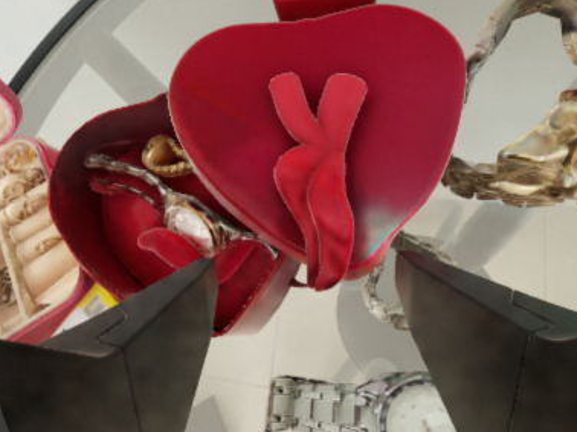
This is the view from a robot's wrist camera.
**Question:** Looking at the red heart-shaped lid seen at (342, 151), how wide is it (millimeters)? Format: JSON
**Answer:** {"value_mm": 129}

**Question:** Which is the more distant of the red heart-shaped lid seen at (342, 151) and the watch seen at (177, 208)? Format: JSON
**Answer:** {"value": "watch"}

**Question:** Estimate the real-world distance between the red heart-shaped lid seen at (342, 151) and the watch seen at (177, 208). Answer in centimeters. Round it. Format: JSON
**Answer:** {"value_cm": 9}

